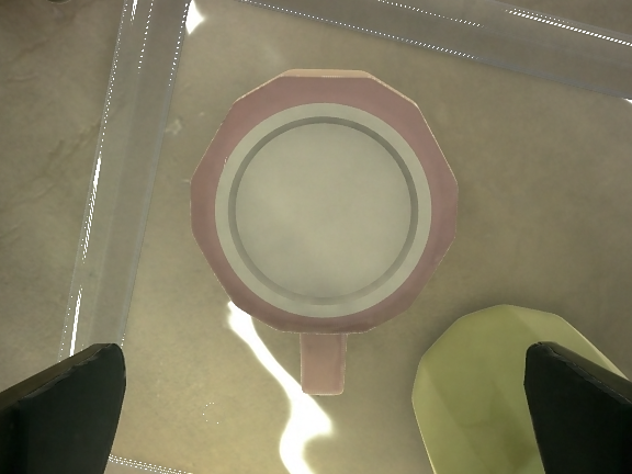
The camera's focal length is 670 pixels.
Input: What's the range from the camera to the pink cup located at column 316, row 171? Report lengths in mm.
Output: 166 mm.
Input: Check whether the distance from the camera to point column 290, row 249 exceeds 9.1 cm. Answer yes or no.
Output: Yes.
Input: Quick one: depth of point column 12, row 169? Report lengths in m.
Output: 0.285 m.
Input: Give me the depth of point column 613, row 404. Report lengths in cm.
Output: 10.2 cm.
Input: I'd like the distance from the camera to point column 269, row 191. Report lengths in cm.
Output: 16.7 cm.
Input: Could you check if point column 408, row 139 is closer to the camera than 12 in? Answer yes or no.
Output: Yes.
